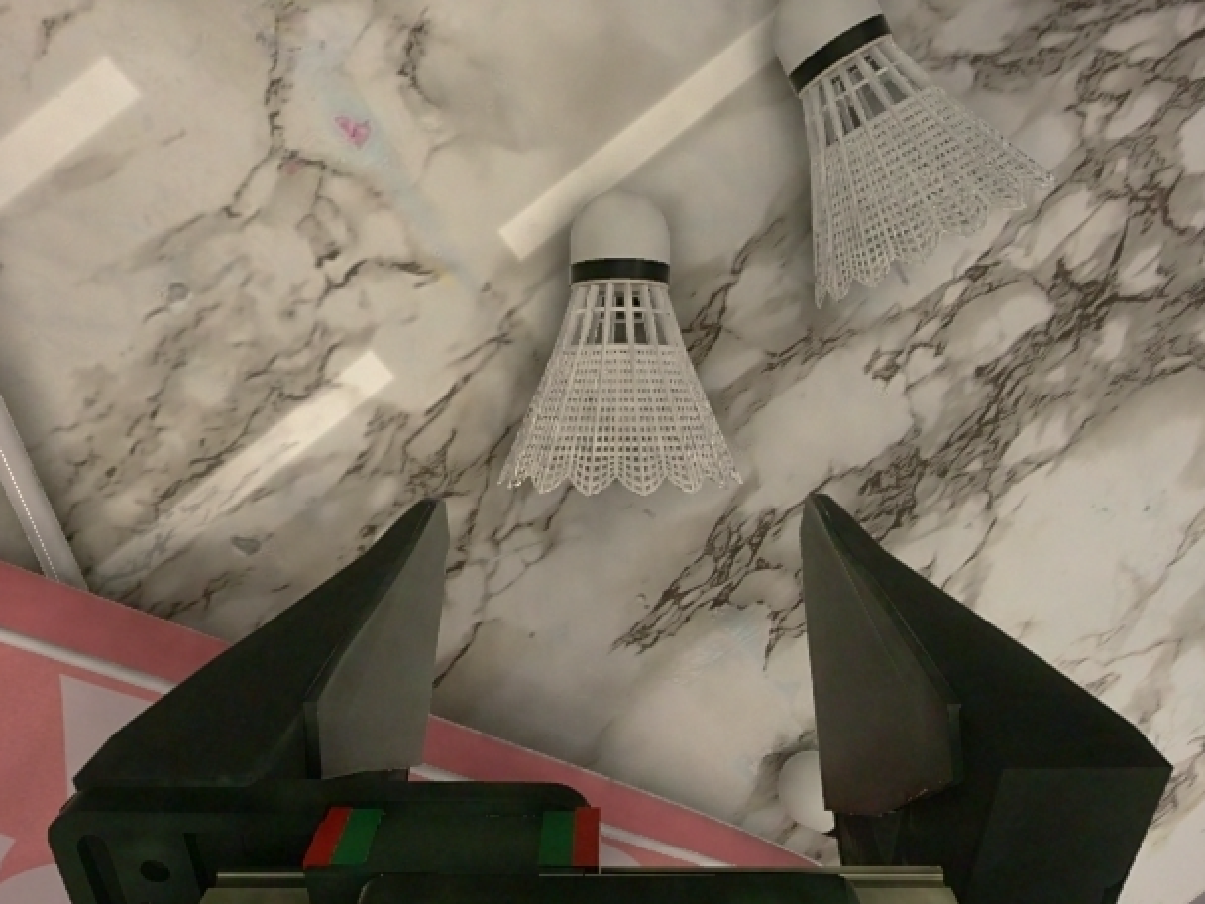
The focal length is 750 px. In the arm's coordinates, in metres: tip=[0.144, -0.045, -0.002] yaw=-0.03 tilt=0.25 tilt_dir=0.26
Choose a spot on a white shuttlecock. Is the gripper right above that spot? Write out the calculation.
White shuttlecock: at (813, 54)
Going straight down, the gripper lands at: (561, 472)
Offset right in the image ≈ 0.063 m
Offset up in the image ≈ 0.112 m
Image right, in the arm's axes = (cos(yaw), sin(yaw)) = (cos(-0.03), sin(-0.03)) = (1.000, -0.030)
Image up, in the arm's axes = (-sin(yaw), cos(yaw)) = (0.030, 1.000)
Move = offset right * image right + offset up * image up = 0.063 * (1.000, -0.030) + 0.112 * (0.030, 1.000) = (0.066, 0.110) m
Target = tip + move = (0.144, -0.045) + (0.066, 0.110) = (0.210, 0.065) m
Distance to move = sqrt(0.066^2 + 0.110^2) = 0.128 m
Lined up (within 0.02 m)? 0.128 >= 0.02, so no
